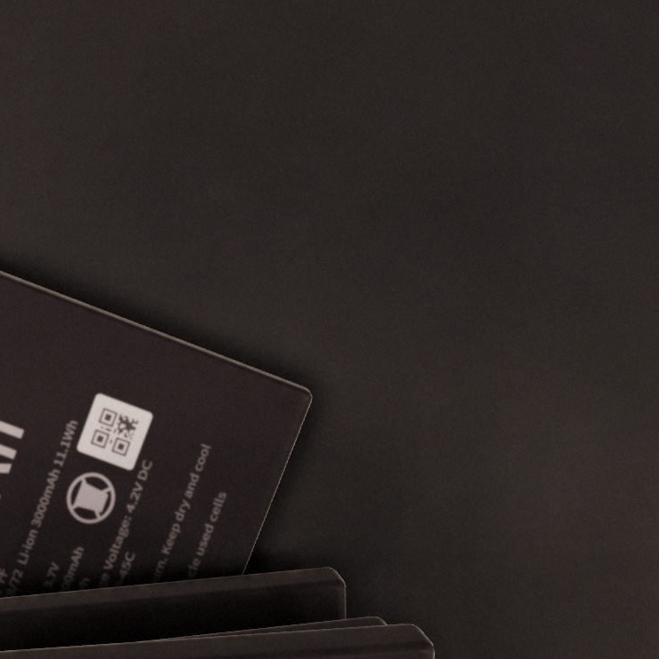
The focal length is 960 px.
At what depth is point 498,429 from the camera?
0.134m

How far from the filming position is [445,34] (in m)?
0.130

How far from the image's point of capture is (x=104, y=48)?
0.413 feet

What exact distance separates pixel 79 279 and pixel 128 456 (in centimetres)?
2.5

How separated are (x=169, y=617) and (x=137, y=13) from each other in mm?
78

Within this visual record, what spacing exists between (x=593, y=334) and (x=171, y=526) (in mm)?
63

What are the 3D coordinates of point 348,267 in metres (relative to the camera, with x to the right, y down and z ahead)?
(0.002, -0.008, 0.131)

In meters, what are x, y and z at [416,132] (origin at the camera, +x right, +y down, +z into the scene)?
(0.011, -0.026, 0.131)

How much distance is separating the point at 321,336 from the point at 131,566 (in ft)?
0.131

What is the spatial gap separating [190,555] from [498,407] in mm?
47

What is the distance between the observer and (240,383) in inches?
4.82

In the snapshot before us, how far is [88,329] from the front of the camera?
12.0 centimetres

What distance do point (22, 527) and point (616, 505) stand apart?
0.081 m

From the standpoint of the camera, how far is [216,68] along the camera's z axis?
128mm

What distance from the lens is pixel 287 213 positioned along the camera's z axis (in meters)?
0.129

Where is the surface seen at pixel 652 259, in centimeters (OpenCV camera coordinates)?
(4.3, -0.9, 13.5)

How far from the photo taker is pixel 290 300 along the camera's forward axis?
0.130 meters

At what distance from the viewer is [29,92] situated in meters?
0.125
